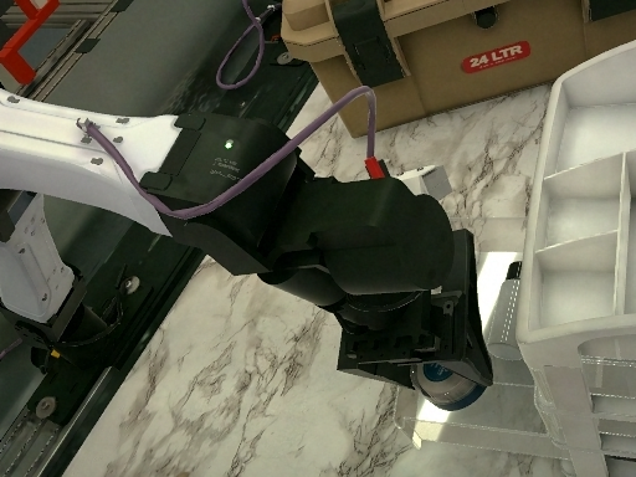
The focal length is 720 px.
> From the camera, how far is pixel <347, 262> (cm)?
43.0 cm
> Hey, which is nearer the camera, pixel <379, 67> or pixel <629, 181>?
Pixel <629, 181>
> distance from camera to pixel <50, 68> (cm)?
143.8 cm
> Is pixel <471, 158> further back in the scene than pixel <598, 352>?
Yes
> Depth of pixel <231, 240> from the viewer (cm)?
42.1 cm
